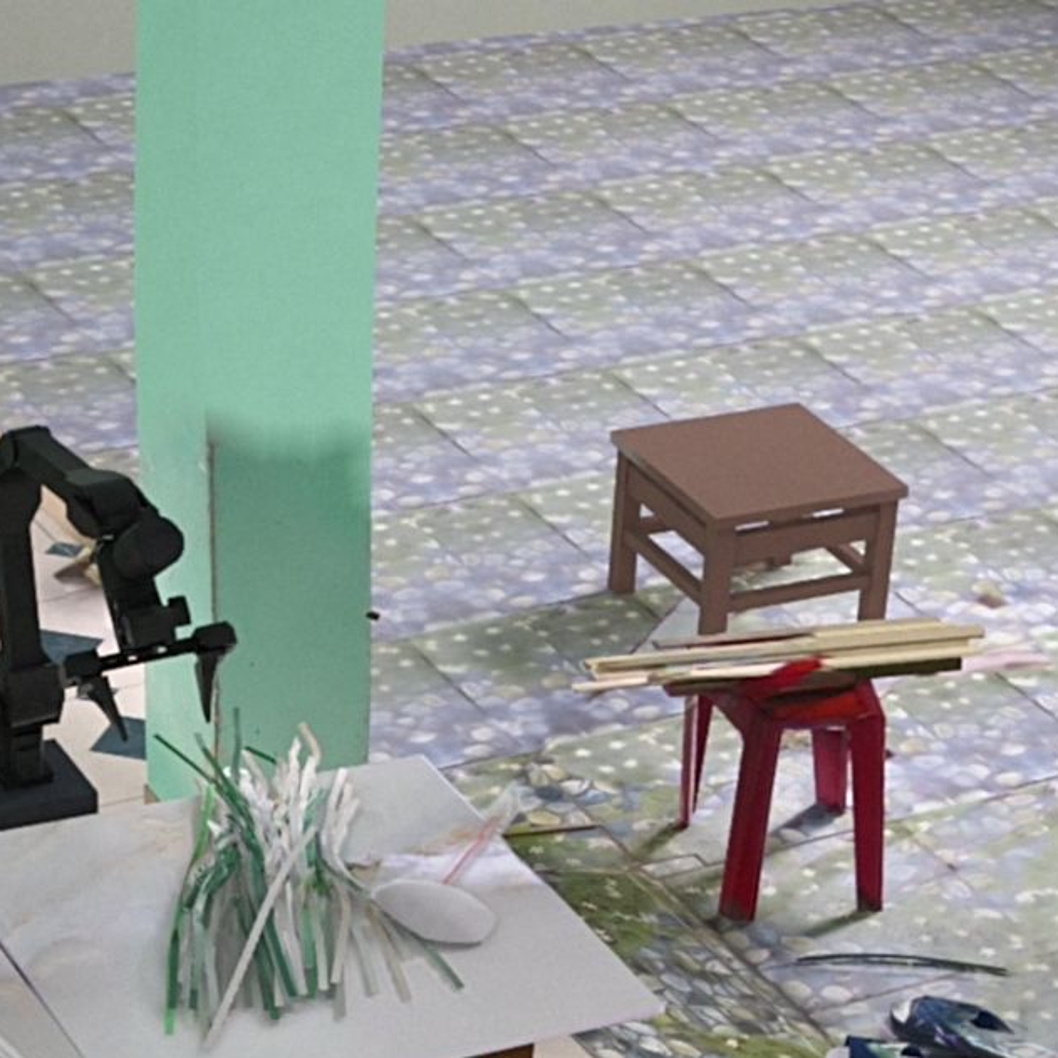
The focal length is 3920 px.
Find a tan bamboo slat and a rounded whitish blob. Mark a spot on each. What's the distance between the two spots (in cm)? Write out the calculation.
Tan bamboo slat: pixel (706, 658), depth ≈ 556.4 cm
Rounded whitish blob: pixel (423, 899), depth ≈ 433.2 cm
Offset across the image ≈ 44.1 cm
Depth offset = 556.4 - 433.2 = 123.2 cm
Straight-line distance = sqrt(offset across the image^2 + depth offset^2) = sqrt(44.1^2 + 123.2^2) = 130.9 cm
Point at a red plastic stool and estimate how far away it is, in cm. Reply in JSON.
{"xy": [842, 736], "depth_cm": 584.0}
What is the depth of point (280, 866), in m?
4.358
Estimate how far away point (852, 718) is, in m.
5.482
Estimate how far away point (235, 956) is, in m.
4.242
